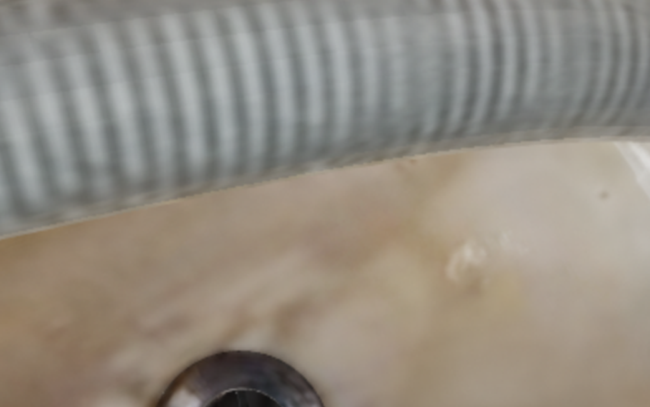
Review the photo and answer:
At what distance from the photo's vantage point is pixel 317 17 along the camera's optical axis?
100mm

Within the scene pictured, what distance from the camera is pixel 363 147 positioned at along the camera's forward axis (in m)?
0.106

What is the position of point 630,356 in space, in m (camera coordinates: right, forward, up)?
(0.099, 0.283, -0.050)

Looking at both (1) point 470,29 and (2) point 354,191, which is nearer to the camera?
(1) point 470,29

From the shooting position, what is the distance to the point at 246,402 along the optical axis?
0.327 metres

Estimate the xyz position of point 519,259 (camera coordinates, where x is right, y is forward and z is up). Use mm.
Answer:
(64, 292, -19)

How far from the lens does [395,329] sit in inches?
11.92

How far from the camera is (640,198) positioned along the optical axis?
0.280 m

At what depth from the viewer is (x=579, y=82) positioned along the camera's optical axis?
0.366 ft

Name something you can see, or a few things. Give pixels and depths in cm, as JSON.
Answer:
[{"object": "grey ribbed drain hose", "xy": [133, 85], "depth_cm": 9.4}]

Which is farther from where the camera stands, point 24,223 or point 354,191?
point 354,191

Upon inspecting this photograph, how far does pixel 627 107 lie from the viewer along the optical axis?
0.118 m

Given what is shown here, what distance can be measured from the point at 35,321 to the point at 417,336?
0.124 m

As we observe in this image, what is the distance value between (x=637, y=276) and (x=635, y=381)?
3.4 cm

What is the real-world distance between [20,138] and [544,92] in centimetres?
6.0

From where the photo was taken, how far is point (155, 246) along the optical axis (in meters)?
0.298
